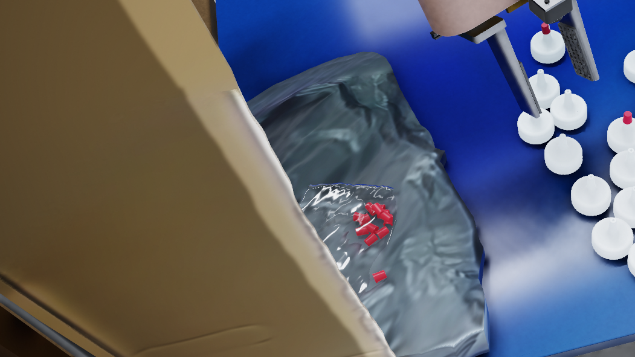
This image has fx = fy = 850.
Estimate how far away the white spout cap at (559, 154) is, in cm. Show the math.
Actual span ≈ 3.3 cm
Edge pixels: (544, 154), (582, 154)
Span in pixels = 582 - 544 = 38 px
Depth = focal length * actual span / span in pixels = 850 * 3.3 / 38 = 73.8 cm
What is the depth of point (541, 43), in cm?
81.9
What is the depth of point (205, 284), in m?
0.455
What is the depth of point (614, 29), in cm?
83.2
